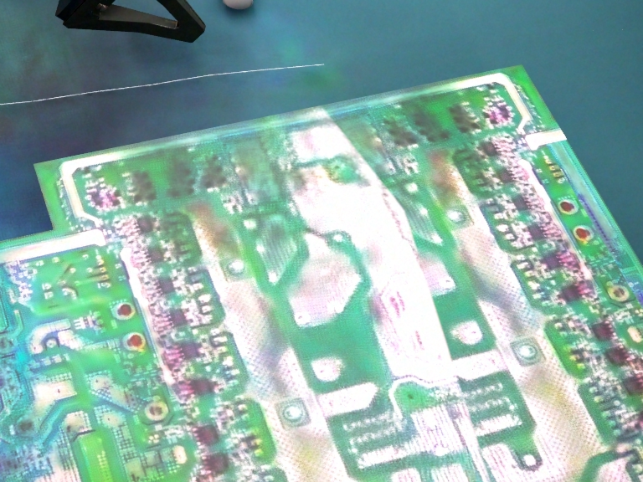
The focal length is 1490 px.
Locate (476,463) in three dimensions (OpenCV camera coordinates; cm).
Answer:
(7.1, 10.1, 68.0)

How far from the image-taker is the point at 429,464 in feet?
2.22

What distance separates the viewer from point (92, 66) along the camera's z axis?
0.95 m

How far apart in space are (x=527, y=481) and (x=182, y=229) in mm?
213

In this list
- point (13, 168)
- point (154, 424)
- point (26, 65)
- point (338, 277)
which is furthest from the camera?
point (26, 65)

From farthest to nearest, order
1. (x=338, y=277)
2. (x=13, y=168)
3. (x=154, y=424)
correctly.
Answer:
(x=13, y=168) > (x=338, y=277) > (x=154, y=424)

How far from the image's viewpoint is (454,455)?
681 millimetres

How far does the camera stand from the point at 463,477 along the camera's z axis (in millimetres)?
675

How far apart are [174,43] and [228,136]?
0.662ft

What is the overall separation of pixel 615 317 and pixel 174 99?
0.34 metres

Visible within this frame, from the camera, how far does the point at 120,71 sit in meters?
0.95

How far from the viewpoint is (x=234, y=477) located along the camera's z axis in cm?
66.5

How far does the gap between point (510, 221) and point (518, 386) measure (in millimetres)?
102

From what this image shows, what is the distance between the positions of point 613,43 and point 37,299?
0.47 m

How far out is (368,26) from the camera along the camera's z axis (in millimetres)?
999

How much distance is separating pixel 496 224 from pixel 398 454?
150 millimetres

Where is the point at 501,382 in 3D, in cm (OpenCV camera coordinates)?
(8.6, 6.7, 70.8)

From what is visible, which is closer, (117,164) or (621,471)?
(621,471)

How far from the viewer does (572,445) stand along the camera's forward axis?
69.0 centimetres

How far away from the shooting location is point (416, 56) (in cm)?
98.4

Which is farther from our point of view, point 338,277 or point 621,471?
point 338,277

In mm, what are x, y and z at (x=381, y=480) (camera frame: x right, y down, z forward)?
(27, 108, 670)

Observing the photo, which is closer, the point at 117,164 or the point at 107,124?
the point at 117,164
